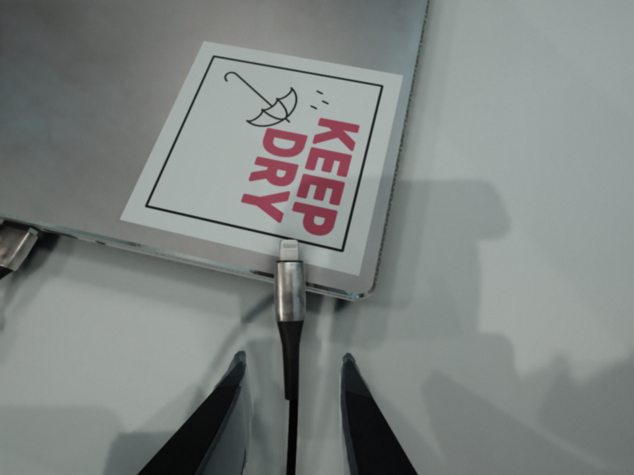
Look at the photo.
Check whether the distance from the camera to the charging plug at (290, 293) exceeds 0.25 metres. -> Nope
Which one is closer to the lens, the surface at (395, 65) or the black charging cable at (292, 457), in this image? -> black charging cable at (292, 457)
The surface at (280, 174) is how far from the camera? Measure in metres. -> 0.146
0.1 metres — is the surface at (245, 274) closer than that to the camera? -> Nope
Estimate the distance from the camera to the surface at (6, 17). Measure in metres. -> 0.181
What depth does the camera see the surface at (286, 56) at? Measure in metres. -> 0.167
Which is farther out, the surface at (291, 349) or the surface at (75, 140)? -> surface at (75, 140)
